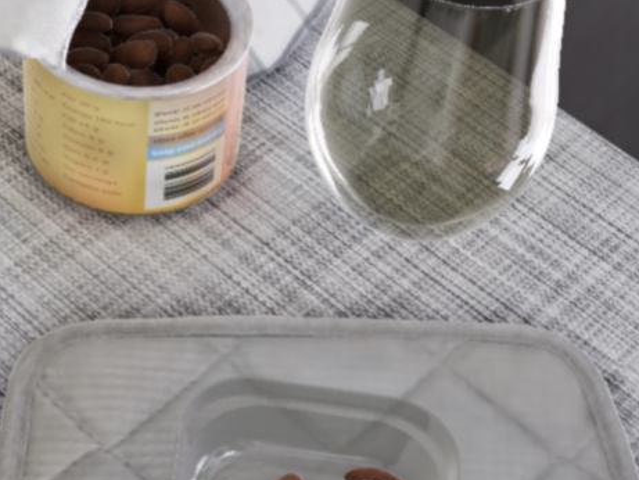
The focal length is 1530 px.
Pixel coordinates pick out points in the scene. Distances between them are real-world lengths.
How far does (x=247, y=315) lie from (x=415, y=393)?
0.212 ft

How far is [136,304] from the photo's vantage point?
54.9 cm

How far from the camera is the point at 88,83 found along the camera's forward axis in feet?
1.737

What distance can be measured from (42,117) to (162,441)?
135 mm

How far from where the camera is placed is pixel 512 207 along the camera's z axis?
605 mm

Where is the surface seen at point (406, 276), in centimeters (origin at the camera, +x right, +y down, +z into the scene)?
(3.3, 1.4, 57.4)

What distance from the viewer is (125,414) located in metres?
0.503

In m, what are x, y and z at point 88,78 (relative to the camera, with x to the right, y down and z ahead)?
(-0.081, -0.057, 0.537)

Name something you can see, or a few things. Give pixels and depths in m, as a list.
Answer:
- almond (137, 54): 0.574 m
- glass cup (406, 126): 0.517 m

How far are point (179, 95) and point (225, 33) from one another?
0.069 m

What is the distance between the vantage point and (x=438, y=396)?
0.523m

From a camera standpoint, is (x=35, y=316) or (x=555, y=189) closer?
(x=35, y=316)

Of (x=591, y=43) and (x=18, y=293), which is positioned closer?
(x=18, y=293)

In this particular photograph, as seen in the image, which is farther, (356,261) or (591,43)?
(591,43)

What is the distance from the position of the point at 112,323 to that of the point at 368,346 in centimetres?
8.9

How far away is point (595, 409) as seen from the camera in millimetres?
531

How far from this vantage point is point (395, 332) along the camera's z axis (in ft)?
1.779

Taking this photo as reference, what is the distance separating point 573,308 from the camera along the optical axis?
1.881ft
